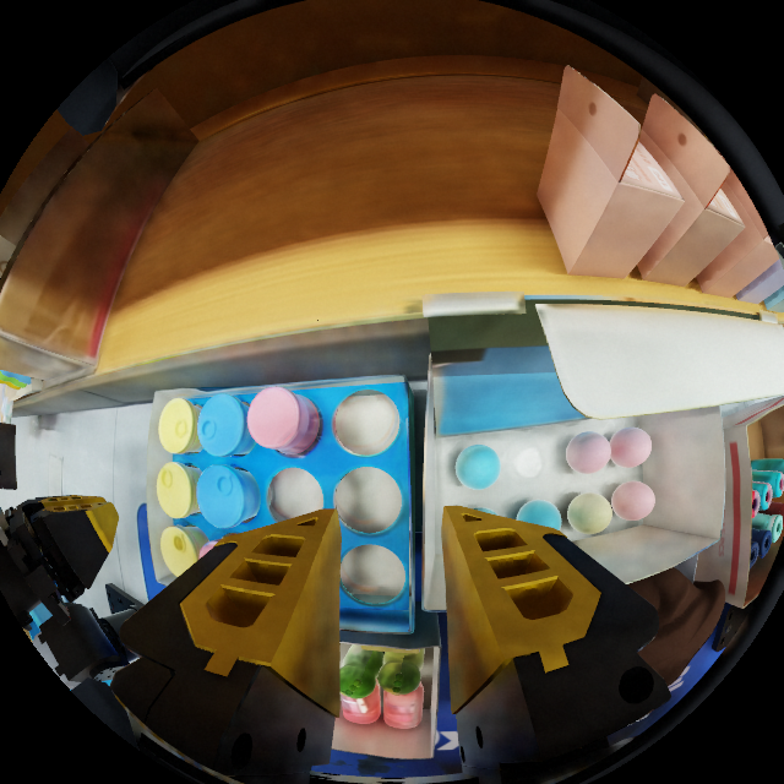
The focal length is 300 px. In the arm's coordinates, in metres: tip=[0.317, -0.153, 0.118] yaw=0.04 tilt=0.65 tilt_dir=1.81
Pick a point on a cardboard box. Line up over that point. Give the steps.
Cardboard box: at (56, 326)
Spot straight below the gripper: (419, 485)
Offset right in the image ~ -0.233 m
Offset up in the image ~ 0.096 m
Image right, in the arm's axes = (cos(yaw), sin(yaw)) = (cos(0.04), sin(0.04)) = (0.999, 0.040)
Image up, in the arm's axes = (-sin(yaw), cos(yaw)) = (-0.040, 0.999)
Move = offset right * image right + offset up * image up = -0.233 * (0.999, 0.040) + 0.096 * (-0.040, 0.999) = (-0.237, 0.087) m
Goal = tip + move = (0.317, -0.153) + (-0.237, 0.087) = (0.080, -0.066) m
Distance to move = sqrt((-0.237)**2 + 0.087**2) = 0.252 m
Already lined up (within 0.02 m)? 0.252 >= 0.02, so no
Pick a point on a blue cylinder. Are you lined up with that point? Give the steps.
Blue cylinder: at (213, 424)
Spot straight below the gripper: (419, 485)
Offset right in the image ~ -0.147 m
Offset up in the image ~ 0.044 m
Image right, in the arm's axes = (cos(yaw), sin(yaw)) = (cos(0.04), sin(0.04)) = (0.999, 0.040)
Image up, in the arm's axes = (-sin(yaw), cos(yaw)) = (-0.040, 0.999)
Move = offset right * image right + offset up * image up = -0.147 * (0.999, 0.040) + 0.044 * (-0.040, 0.999) = (-0.149, 0.038) m
Goal = tip + move = (0.317, -0.153) + (-0.149, 0.038) = (0.168, -0.115) m
Distance to move = sqrt((-0.149)**2 + 0.038**2) = 0.154 m
Lined up (within 0.02 m)? 0.154 >= 0.02, so no
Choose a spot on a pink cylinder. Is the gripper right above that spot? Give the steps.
Pink cylinder: at (298, 420)
Spot straight below the gripper: (419, 485)
Offset right in the image ~ -0.070 m
Offset up in the image ~ 0.045 m
Image right, in the arm's axes = (cos(yaw), sin(yaw)) = (cos(0.04), sin(0.04)) = (0.999, 0.040)
Image up, in the arm's axes = (-sin(yaw), cos(yaw)) = (-0.040, 0.999)
Move = offset right * image right + offset up * image up = -0.070 * (0.999, 0.040) + 0.045 * (-0.040, 0.999) = (-0.072, 0.042) m
Goal = tip + move = (0.317, -0.153) + (-0.072, 0.042) = (0.245, -0.111) m
Distance to move = sqrt((-0.072)**2 + 0.042**2) = 0.083 m
Lined up (within 0.02 m)? 0.083 >= 0.02, so no
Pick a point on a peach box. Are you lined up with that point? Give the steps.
Peach box: at (618, 202)
Spot straight below the gripper: (419, 485)
Offset right in the image ~ 0.085 m
Offset up in the image ~ 0.092 m
Image right, in the arm's axes = (cos(yaw), sin(yaw)) = (cos(0.04), sin(0.04)) = (0.999, 0.040)
Image up, in the arm's axes = (-sin(yaw), cos(yaw)) = (-0.040, 0.999)
Move = offset right * image right + offset up * image up = 0.085 * (0.999, 0.040) + 0.092 * (-0.040, 0.999) = (0.081, 0.095) m
Goal = tip + move = (0.317, -0.153) + (0.081, 0.095) = (0.398, -0.058) m
Distance to move = sqrt(0.081**2 + 0.095**2) = 0.125 m
Lined up (within 0.02 m)? 0.125 >= 0.02, so no
